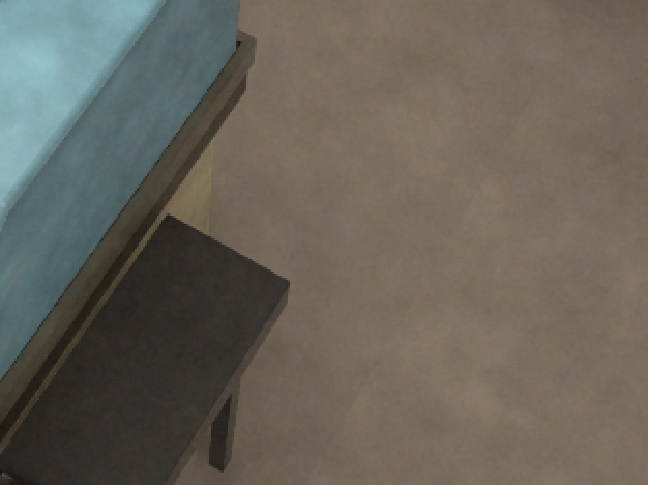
Is the surface at (154, 351) or is the surface at (433, 255) the farther one from the camera?
A) the surface at (154, 351) B) the surface at (433, 255)
B) the surface at (433, 255)
depth of the surface at (315, 307)
A) 3.66 meters B) 5.24 meters
A) 3.66 meters
depth from camera for the surface at (299, 9)
A) 2.00 meters B) 4.04 meters C) 8.17 meters
B) 4.04 meters
How far away does the surface at (508, 363) sit from the point where this was shot?
A) 6.70 meters B) 3.65 meters
B) 3.65 meters
Taking depth into account, what's the distance between the surface at (334, 220) and the surface at (508, 363)?
A) 1.84 meters B) 1.01 meters C) 0.56 meters
C) 0.56 meters
